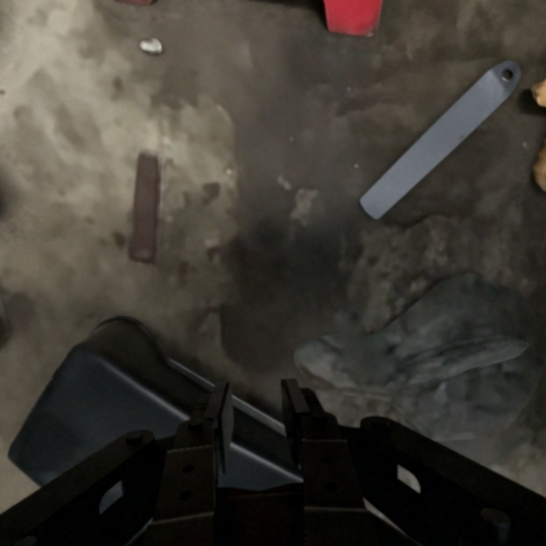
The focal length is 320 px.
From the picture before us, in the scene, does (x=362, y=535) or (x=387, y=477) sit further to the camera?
(x=387, y=477)

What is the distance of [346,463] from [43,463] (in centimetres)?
20.9

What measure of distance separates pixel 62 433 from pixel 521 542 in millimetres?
222

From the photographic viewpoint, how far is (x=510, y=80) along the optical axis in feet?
0.951

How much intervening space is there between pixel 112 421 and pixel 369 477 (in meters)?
0.157

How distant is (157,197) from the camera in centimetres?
24.9

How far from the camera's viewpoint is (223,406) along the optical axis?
11.6cm

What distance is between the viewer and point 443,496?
7.3 cm

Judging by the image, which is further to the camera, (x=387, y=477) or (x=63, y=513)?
(x=387, y=477)

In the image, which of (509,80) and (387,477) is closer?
(387,477)

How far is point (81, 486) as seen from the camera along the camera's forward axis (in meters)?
0.071

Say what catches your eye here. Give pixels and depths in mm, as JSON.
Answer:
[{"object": "grey rag", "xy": [488, 354], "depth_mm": 252}, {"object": "grey metal strip", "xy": [445, 138], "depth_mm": 280}]

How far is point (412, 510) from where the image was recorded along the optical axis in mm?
86

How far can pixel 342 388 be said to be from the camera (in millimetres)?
253

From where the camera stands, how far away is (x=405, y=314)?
26.4cm

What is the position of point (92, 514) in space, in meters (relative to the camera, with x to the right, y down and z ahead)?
(-0.046, 0.062, 0.071)

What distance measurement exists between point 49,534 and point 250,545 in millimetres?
46

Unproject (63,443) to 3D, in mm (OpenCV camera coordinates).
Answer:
(-131, 109, 180)
